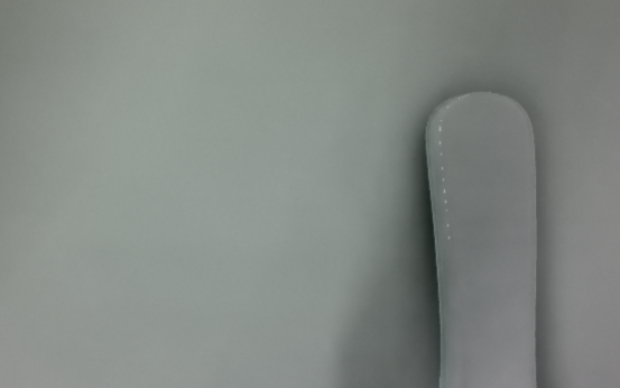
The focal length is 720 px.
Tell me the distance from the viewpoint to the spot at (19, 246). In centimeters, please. 11.7 centimeters
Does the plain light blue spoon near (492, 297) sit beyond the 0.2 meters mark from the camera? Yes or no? no
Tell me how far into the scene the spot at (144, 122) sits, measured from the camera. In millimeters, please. 117 millimeters
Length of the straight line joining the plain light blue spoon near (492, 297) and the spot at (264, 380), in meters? 0.041 meters
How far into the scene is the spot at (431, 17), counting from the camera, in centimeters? 11.9 centimeters
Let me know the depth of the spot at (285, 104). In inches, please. 4.7 inches
